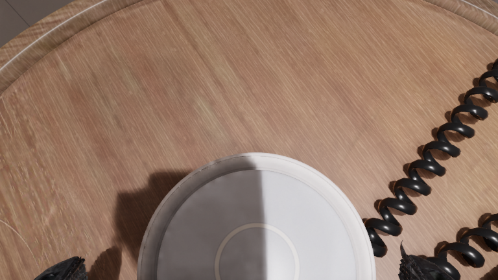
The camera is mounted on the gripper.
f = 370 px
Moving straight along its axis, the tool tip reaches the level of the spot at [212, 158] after 75 millimetres.
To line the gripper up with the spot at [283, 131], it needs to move 18 millimetres to the right.
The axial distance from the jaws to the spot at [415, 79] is 104 millimetres.
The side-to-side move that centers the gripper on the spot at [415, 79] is 91 millimetres to the right.
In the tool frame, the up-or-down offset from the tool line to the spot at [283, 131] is 16 millimetres up.
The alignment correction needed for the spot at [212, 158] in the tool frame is 18 millimetres to the left and 5 millimetres up.
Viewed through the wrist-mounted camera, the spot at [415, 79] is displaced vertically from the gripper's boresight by 39 millimetres up.
